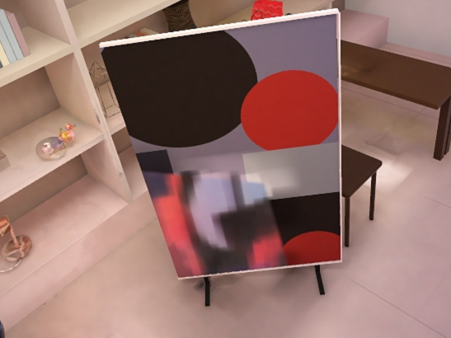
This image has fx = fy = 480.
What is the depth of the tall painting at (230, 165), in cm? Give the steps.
Physical span ≈ 90.2 cm
Edges: (144, 178), (341, 149)
Span in pixels = √((341 − 144)² + (178 − 149)²) = 199 px
Depth = focal length × physical span / span in pixels = 480 × 90.2 / 199 = 217.6 cm
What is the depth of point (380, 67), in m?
3.146
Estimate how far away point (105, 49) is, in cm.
183.4
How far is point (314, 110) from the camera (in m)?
2.019
